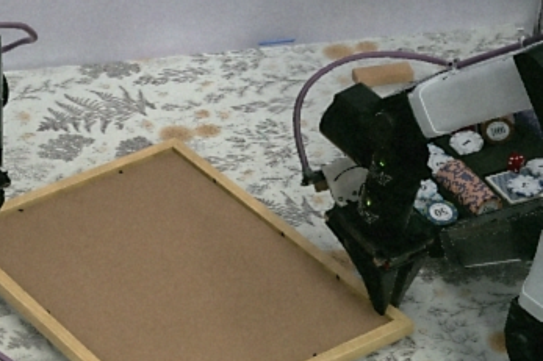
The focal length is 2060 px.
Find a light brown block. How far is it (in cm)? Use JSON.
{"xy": [359, 75], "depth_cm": 265.1}
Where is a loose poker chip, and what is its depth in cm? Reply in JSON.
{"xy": [525, 186], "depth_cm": 240.7}
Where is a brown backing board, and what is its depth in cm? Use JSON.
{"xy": [183, 332], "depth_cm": 223.7}
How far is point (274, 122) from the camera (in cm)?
259.3
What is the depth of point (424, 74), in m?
2.69
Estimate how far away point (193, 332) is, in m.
2.24
